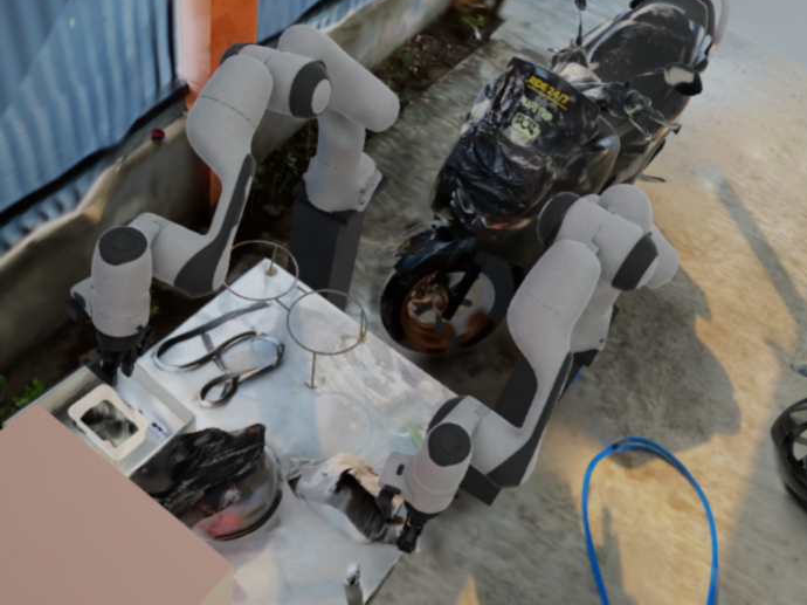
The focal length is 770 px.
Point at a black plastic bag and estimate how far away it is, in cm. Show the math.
Position in the image: (473, 173)
Endpoints: (450, 154), (539, 201)
Apparent span = √((539 − 450)² + (201 − 154)²) = 101 px
Actual span ≈ 29.2 cm
Distance from the camera = focal length × actual span / apparent span = 770 × 29.2 / 101 = 222.6 cm
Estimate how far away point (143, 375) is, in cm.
152.6
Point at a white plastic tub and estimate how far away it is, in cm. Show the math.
Position in the image: (83, 406)
Endpoints: (85, 395), (136, 446)
Apparent span = √((136 − 85)² + (446 − 395)²) = 72 px
Actual span ≈ 13.6 cm
Distance from the camera = focal length × actual span / apparent span = 770 × 13.6 / 72 = 145.4 cm
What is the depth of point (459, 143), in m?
2.21
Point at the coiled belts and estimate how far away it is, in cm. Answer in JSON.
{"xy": [212, 383], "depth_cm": 158.7}
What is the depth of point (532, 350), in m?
1.25
